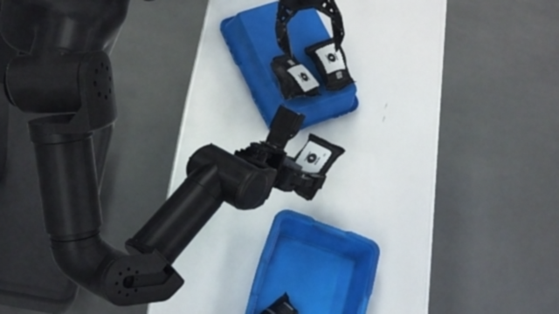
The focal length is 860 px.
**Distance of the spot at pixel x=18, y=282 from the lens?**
approx. 7.1 ft

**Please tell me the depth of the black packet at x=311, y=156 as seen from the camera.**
approx. 5.7 ft

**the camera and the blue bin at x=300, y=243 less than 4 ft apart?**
nope

